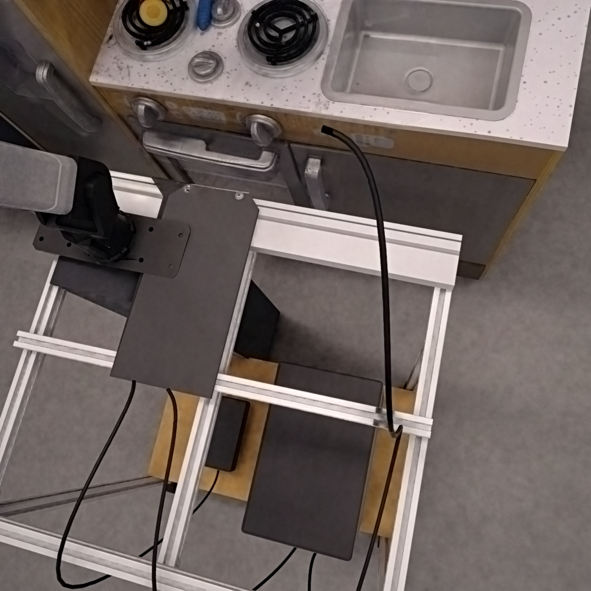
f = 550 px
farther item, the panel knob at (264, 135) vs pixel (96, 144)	Pixel (96, 144).
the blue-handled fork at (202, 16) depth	811 mm.
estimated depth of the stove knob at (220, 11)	804 mm.
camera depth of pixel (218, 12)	805 mm.
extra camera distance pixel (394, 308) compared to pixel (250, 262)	627 mm.
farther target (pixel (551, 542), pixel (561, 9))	Pixel (551, 542).
